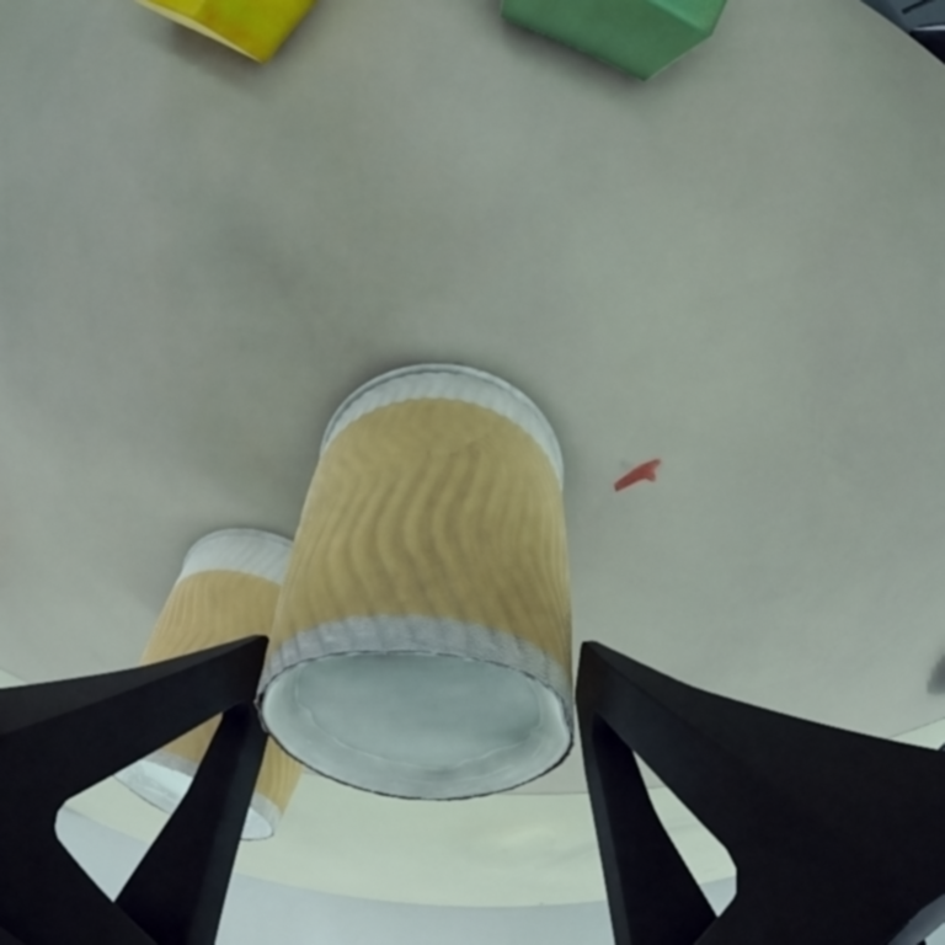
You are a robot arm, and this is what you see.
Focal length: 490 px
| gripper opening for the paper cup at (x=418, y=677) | 2.0 inches |
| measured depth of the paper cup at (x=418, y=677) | 2.7 inches |
